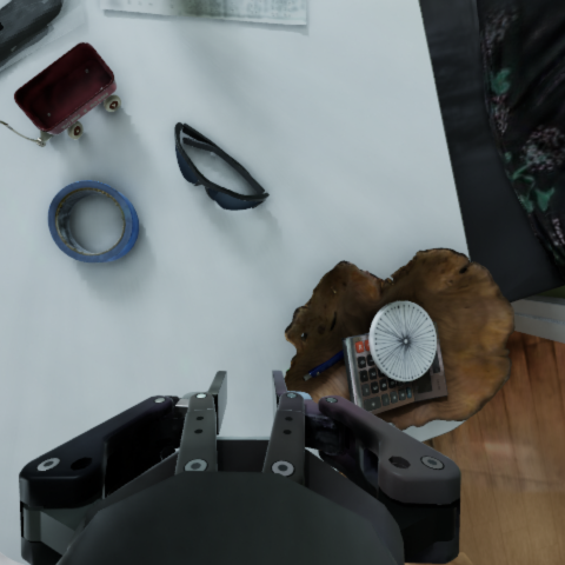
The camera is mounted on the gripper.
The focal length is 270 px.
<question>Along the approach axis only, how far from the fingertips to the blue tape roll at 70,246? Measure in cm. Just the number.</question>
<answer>14.4</answer>
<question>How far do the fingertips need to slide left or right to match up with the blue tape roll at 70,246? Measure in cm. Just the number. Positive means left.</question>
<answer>21.5</answer>
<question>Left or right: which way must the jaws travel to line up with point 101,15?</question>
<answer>left</answer>
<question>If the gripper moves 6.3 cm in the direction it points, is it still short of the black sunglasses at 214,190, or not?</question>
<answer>Yes.</answer>
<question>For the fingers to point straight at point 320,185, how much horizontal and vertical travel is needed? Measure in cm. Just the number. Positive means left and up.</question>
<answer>(-9.0, 19.4)</answer>
